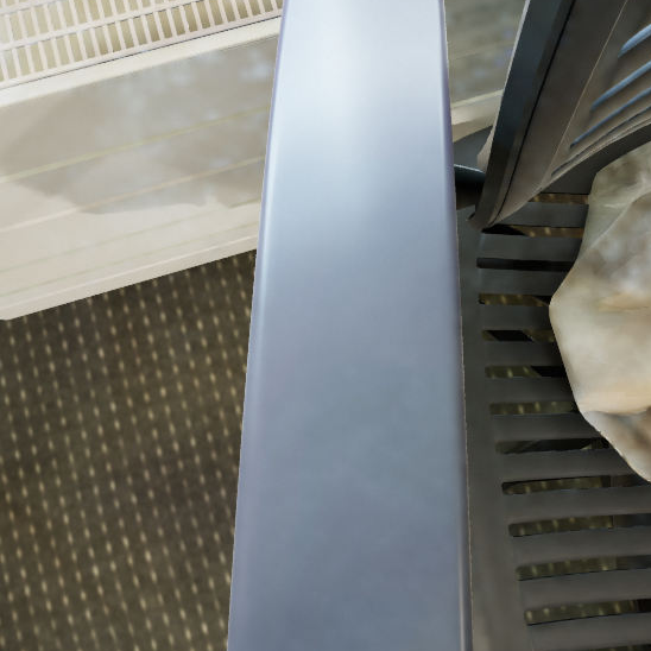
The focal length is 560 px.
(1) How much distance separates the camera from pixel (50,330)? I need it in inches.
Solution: 35.0 in.
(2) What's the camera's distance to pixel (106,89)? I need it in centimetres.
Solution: 27.4 cm.
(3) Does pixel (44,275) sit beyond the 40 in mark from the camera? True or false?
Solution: False.
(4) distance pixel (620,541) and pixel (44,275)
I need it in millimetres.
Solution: 544 mm.
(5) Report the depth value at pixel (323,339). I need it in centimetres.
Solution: 13.3 cm.
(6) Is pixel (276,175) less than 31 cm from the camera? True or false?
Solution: True.
